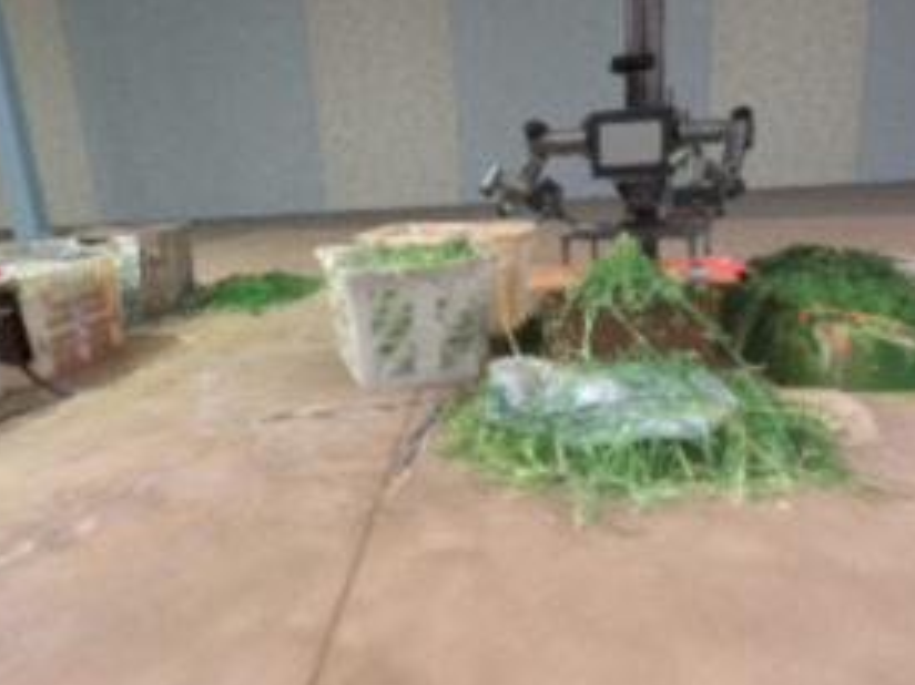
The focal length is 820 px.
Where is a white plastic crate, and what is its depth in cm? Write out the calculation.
Pixel: (470, 274)
Edge pixels: (409, 266), (419, 381)
Span in pixels = sqrt((419 - 409)**2 + (381 - 266)**2) = 115 px
Real span ~ 34.1 cm
Distance from the camera = focal length * real span / span in pixels = 820 * 34.1 / 115 = 243.1 cm
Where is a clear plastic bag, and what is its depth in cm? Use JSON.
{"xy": [590, 394], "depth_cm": 196.6}
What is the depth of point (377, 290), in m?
2.34
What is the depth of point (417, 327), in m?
2.41
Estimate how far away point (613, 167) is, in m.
2.96
